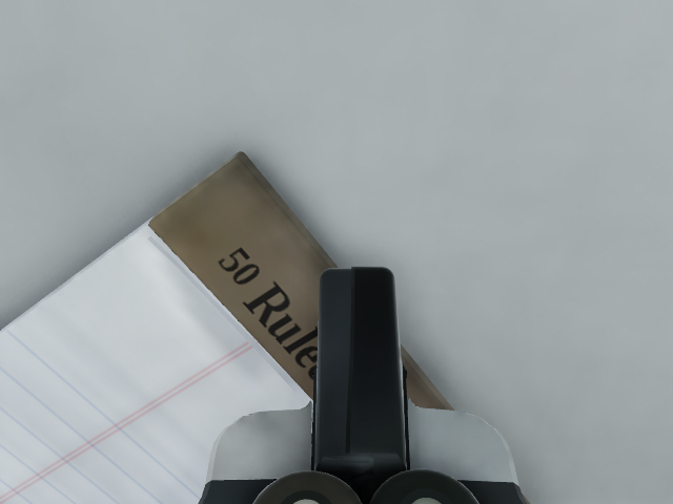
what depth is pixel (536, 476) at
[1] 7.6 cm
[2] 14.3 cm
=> [2]
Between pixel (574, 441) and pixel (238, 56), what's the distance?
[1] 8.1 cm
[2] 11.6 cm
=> [2]
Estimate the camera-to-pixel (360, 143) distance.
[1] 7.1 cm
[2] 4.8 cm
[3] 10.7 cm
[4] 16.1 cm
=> [3]
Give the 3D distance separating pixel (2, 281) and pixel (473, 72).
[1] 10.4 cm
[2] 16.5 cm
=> [1]
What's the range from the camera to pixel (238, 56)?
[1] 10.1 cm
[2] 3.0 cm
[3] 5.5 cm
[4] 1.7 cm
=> [1]
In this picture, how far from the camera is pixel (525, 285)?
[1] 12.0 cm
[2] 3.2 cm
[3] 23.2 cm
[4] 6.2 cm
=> [1]
